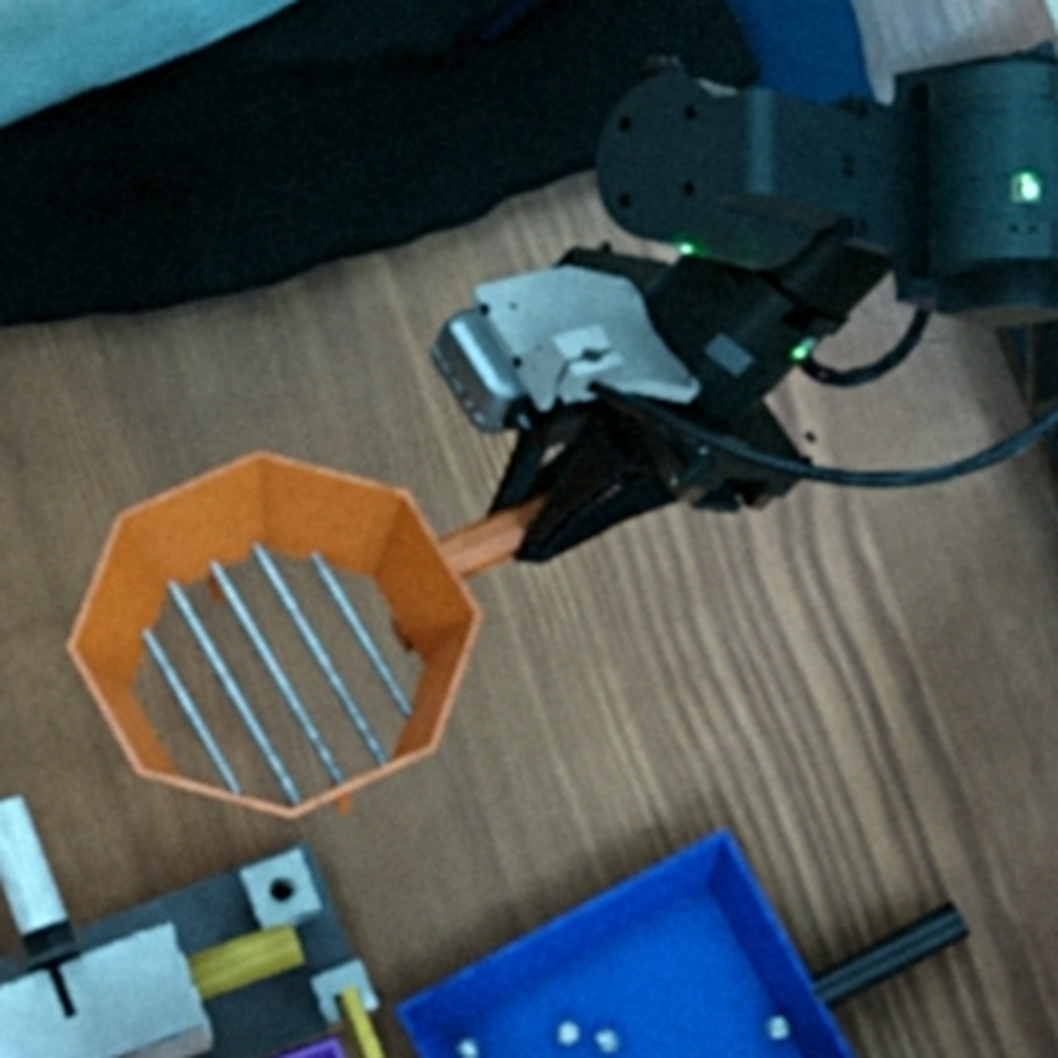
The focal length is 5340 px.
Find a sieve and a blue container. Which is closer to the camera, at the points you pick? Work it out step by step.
Sieve: at (435, 570), depth ≈ 192.2 cm
Blue container: at (689, 1028), depth ≈ 212.7 cm
Depths: 192.2 < 212.7
Closer to the camera: sieve
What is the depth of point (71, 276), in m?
2.17
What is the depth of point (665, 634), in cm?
215.9
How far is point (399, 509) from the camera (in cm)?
193.5
